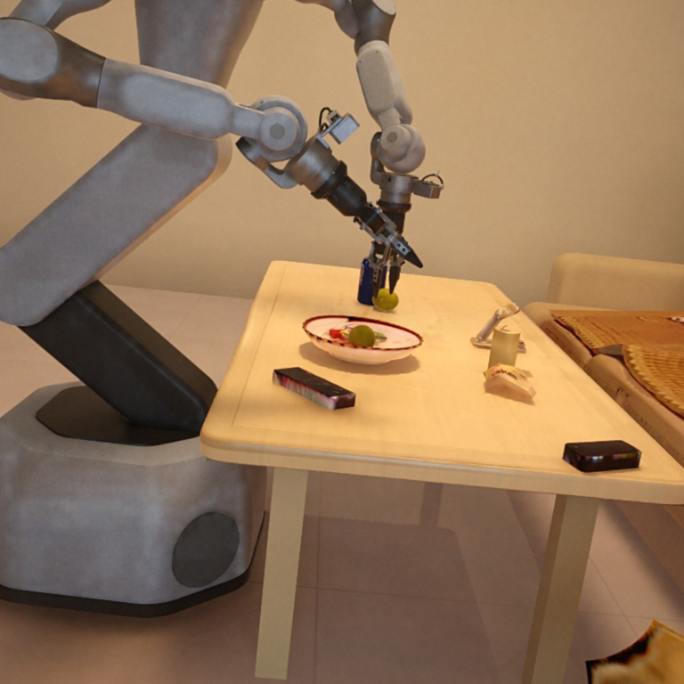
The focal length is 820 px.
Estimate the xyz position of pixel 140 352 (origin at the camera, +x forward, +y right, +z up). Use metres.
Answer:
(1.483, -0.364, -0.018)

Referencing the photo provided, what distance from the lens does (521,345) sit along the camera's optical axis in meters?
1.714

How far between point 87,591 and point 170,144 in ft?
2.496

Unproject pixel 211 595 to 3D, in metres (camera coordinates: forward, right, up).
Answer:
(1.456, -0.231, -0.449)

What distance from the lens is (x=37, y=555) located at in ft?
4.477

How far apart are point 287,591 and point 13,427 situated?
0.584 metres

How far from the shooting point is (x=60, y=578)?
4.508ft

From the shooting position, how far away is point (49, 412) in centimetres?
152.1

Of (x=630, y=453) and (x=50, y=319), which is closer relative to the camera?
(x=630, y=453)

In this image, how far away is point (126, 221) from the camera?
1.402 meters

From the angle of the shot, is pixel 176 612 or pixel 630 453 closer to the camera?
pixel 630 453

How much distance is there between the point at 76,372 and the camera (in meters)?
1.497

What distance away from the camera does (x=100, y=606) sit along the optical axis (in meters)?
1.382

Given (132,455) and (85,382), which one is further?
(85,382)

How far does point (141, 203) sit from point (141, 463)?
0.439 metres

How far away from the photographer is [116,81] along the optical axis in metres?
1.105

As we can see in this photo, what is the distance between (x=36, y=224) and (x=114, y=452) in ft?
1.357

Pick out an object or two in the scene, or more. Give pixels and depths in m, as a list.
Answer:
- white plate (314,327): 1.595 m
- wrapped snack (507,371): 1.411 m
- metallic stand (483,337): 1.738 m
- long dark block (333,394): 1.249 m
- black rectangular block (611,459): 1.124 m
